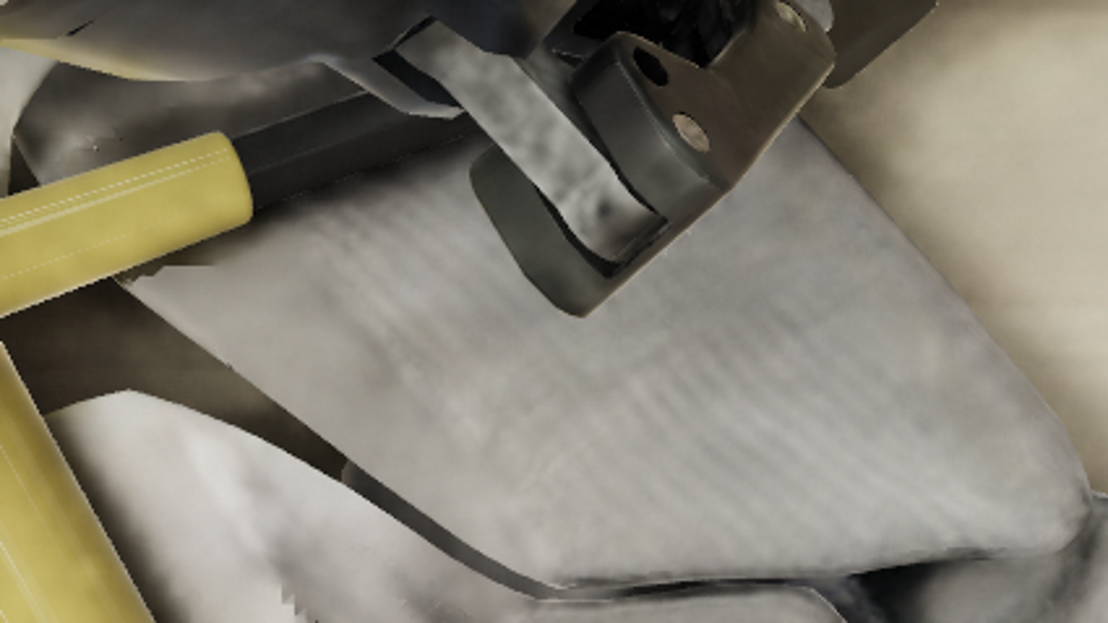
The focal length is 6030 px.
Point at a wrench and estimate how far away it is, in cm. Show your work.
Pixel: (58, 251)
Endpoints: (208, 133), (242, 224)
Size in pixels = sqrt((242 - 208)^2 + (224 - 133)^2) = 97 px
Actual size: about 1.3 cm
Distance = focal length * actual size / size in pixels = 6030 * 1.3 / 97 = 80.8 cm
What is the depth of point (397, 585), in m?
0.790
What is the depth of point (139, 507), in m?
0.780
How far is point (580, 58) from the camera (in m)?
0.803
